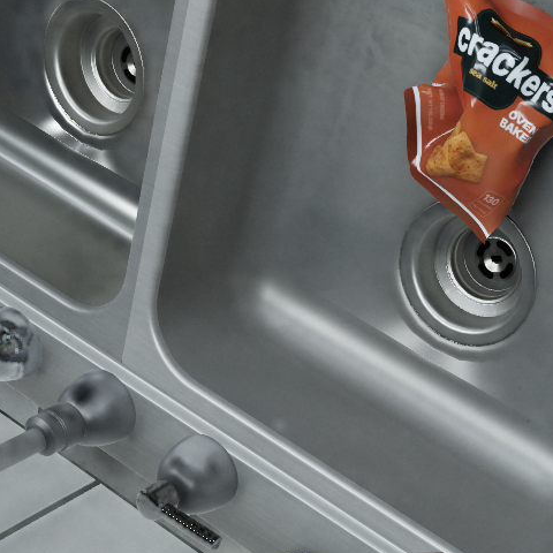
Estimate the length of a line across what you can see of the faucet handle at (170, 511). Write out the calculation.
Real size ≈ 6.0 cm
Edge pixels: (146, 487), (205, 546)
Size in pixels = √((205 − 146)² + (546 − 487)²) = 83 px
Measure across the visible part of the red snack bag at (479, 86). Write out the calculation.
Real size ≈ 13.1 cm
Edge pixels: (410, 169), (543, 11)
Size in pixels = √((543 − 410)² + (169 − 11)²) = 207 px
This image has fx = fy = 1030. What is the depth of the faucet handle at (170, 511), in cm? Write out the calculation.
Distance from the camera = focal length × real size ÷ size in pixels = 1030 × 6.0 ÷ 83 = 74.5 cm
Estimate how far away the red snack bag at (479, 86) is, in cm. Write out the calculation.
Distance from the camera = focal length × real size ÷ size in pixels = 1030 × 13.1 ÷ 207 = 65.2 cm
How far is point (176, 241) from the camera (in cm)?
74.3
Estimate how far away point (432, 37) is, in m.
0.71
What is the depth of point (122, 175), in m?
0.89
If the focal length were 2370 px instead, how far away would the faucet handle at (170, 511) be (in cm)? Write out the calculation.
Distance from the camera = focal length × real size ÷ size in pixels = 2370 × 6.0 ÷ 83 = 171.3 cm
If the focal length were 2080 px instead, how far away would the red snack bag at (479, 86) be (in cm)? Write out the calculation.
Distance from the camera = focal length × real size ÷ size in pixels = 2080 × 13.1 ÷ 207 = 131.6 cm
